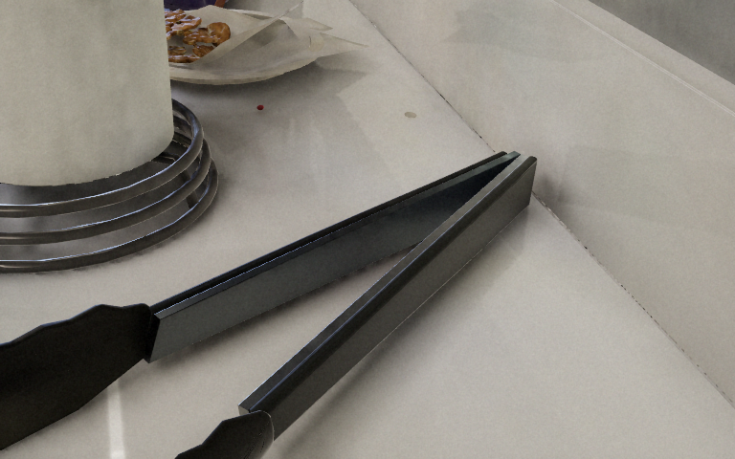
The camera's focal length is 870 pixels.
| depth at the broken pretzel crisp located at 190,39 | 61.9 cm |
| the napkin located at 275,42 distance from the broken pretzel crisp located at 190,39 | 6.2 cm |
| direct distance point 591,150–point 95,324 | 23.9 cm |
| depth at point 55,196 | 45.1 cm |
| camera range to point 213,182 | 46.0 cm |
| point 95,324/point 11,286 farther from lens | Point 11,286 |
